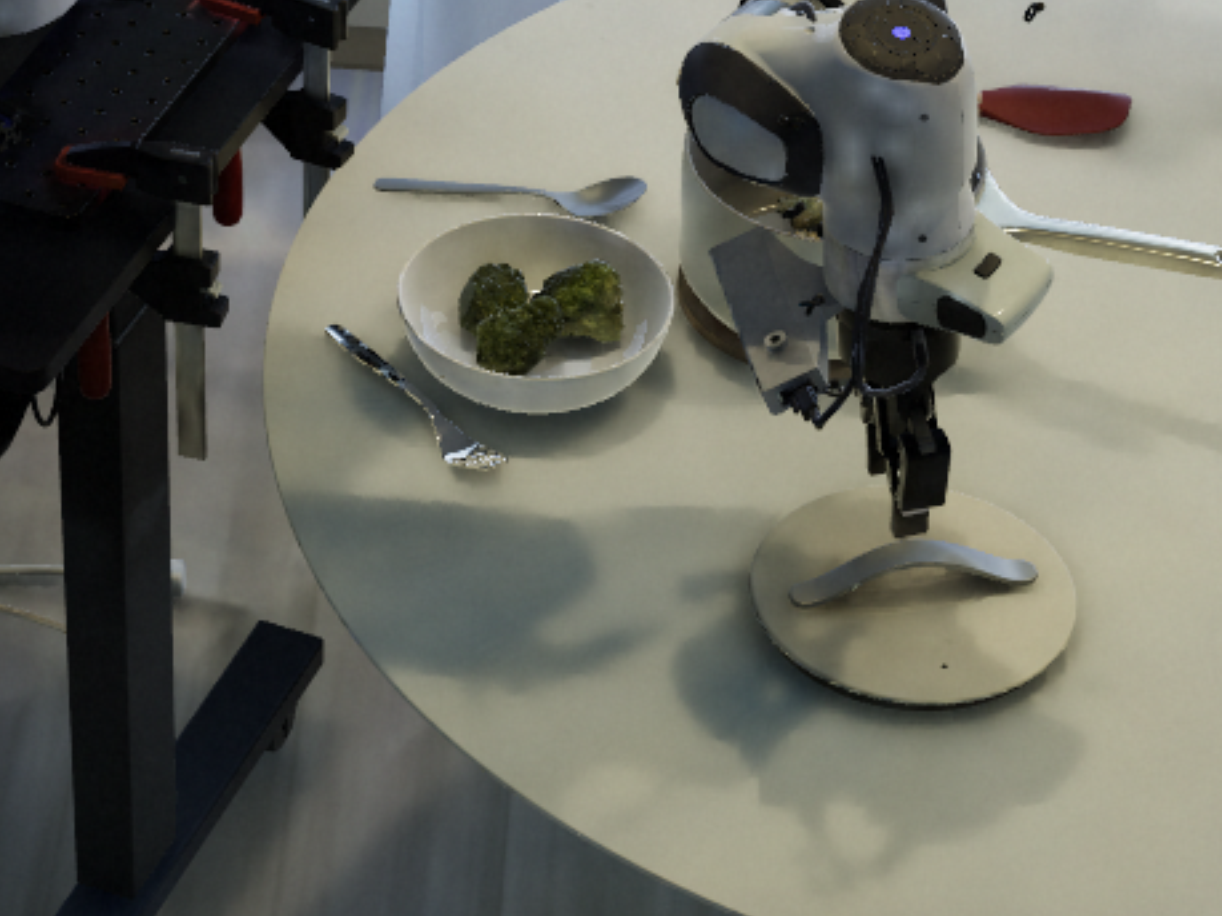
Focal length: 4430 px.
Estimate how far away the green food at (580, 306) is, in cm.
283.0
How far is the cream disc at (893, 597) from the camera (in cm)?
272.8
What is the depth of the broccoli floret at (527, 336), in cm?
290.6
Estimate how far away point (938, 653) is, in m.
2.683
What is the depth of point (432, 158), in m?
3.062
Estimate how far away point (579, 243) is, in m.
2.932
